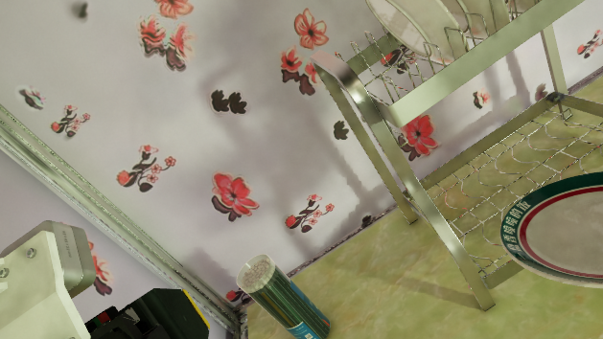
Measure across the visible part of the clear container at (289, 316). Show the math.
Real size: about 6.5 cm
Edges: (279, 323), (306, 296)
Size in pixels = sqrt((306 - 279)^2 + (323 - 296)^2) = 38 px
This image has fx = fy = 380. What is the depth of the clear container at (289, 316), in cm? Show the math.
Depth = focal length * real size / size in pixels = 380 * 6.5 / 38 = 65.0 cm
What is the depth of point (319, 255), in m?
0.910
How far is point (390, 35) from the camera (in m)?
0.629
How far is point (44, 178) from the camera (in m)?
0.668
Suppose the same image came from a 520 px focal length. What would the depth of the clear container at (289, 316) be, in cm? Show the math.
Depth = focal length * real size / size in pixels = 520 * 6.5 / 38 = 88.9 cm
